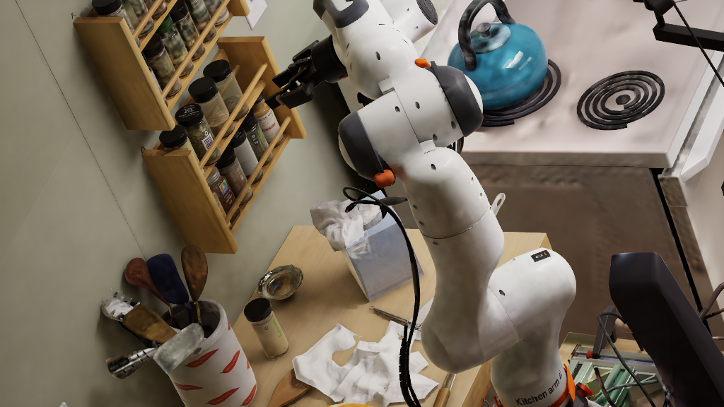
What depth would a depth sensor at the camera report for the surface at (622, 386), in feet? Round it. Reply in plain English.
Answer:
I'd estimate 12ft.
distance camera the turner near (167, 362)
(in feet) Round it. Reply in plain English.
Answer:
About 12ft.
How far from the camera would you say the surface at (22, 90) is, in feet? Round it. Reply in plain English.
Answer:
12ft or so.
Find the real distance, not the image one, between the surface at (469, 297) and the crumpled white paper towels near (348, 385). (in feet) Round it. Reply in plain English.
Answer:
About 2ft apart.
whether the surface at (32, 51) is farther from the viewer than the round dish near (293, 278)
Answer:
No
How far is the blue kettle near (508, 83) from where the picture was taken, in feet? Round it. Reply in plain English.
Answer:
14ft or so.
the depth at the crumpled white paper towels near (348, 385), in feet? Round it. Reply in plain English.
Answer:
13ft, roughly.
So is the wooden spoon near (190, 268) further from the camera than 30ft, would you say?
Answer:
No
